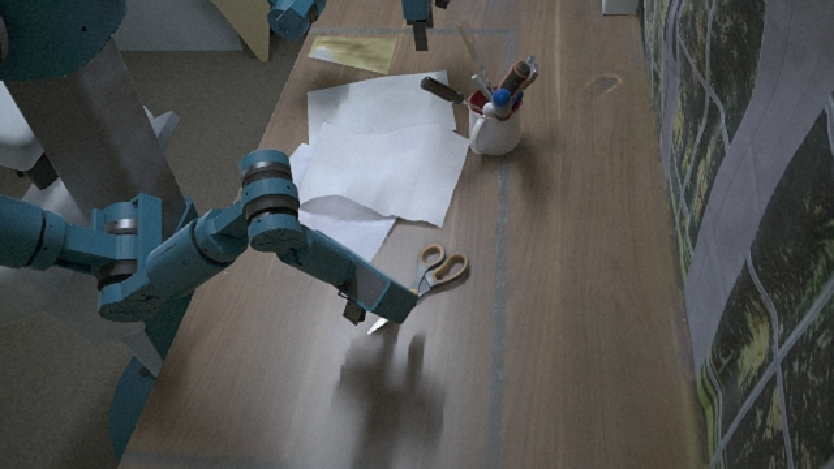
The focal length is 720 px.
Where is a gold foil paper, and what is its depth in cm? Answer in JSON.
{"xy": [345, 51], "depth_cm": 156.4}
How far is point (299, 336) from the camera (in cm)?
105.0
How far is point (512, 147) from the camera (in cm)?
128.3
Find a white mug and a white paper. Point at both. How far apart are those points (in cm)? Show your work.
White mug: at (502, 138), depth ≈ 125.6 cm
White paper: at (411, 186), depth ≈ 123.7 cm
Difference in the image plane ≈ 18.1 cm
Depth difference = 125.6 - 123.7 = 1.9 cm
Total distance = √(difference in the image plane² + depth difference²) = √(18.1² + 1.9²) = 18.2 cm
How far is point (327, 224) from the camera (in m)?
1.201
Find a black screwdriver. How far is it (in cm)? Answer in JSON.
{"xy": [431, 84], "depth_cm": 115.5}
